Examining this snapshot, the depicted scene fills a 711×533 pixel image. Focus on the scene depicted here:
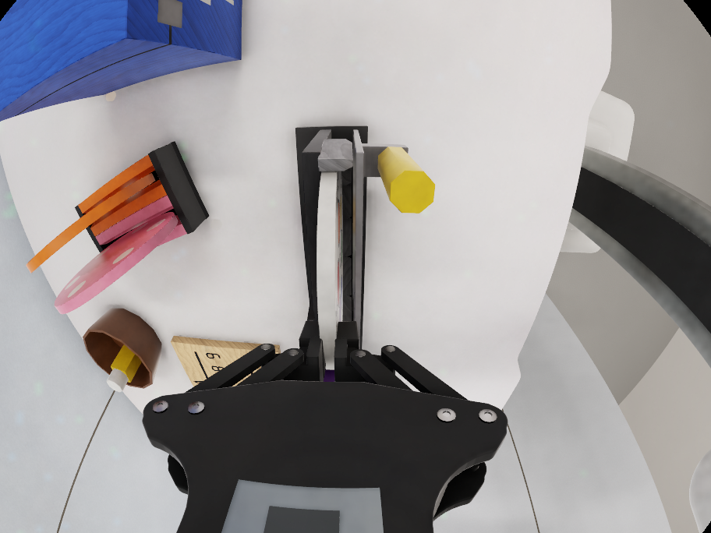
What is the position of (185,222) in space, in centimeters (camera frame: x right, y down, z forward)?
(-11.1, -3.0, 17.3)

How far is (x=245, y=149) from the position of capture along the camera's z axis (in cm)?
17.8

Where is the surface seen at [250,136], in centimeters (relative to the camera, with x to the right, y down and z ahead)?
(-6.7, -8.5, 17.4)

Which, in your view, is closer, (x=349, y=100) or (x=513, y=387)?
(x=349, y=100)

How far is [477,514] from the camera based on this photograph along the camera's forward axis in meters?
0.45

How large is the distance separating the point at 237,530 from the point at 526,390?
894 millimetres

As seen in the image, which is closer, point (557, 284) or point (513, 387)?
point (513, 387)

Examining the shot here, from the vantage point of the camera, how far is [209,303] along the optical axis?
0.809ft

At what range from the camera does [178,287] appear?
0.24 metres

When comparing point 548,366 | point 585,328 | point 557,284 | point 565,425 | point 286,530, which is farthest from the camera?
point 585,328

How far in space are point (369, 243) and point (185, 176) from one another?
14.1 centimetres

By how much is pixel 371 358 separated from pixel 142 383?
1.037ft

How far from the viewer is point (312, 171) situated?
108 millimetres

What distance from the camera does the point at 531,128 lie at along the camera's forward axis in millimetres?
170

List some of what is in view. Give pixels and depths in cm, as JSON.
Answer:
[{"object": "white disc", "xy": [333, 231], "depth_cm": 9.7}, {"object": "pink disc", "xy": [160, 226], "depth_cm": 15.0}, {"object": "yellow vial", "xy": [122, 363], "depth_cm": 22.8}, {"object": "tub", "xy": [106, 337], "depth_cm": 25.8}, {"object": "orange disc", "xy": [31, 266], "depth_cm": 9.2}]

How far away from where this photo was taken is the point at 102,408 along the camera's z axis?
0.29 m

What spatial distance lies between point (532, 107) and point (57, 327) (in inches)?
21.13

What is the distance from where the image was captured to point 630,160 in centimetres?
85.0
